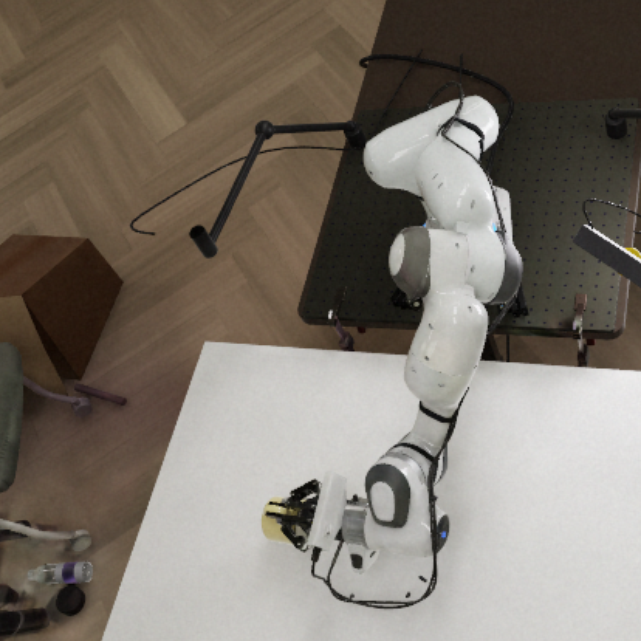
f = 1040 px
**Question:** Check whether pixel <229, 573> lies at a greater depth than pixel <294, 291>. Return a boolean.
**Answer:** false

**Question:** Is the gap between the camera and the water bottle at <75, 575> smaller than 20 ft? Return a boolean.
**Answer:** true

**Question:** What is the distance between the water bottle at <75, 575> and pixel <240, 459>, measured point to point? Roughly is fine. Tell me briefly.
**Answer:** distance from the water bottle at <75, 575> to pixel <240, 459> is roughly 3 ft

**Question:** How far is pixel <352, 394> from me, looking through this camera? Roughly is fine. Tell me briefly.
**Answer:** In camera coordinates, pixel <352, 394> has a depth of 7 ft.

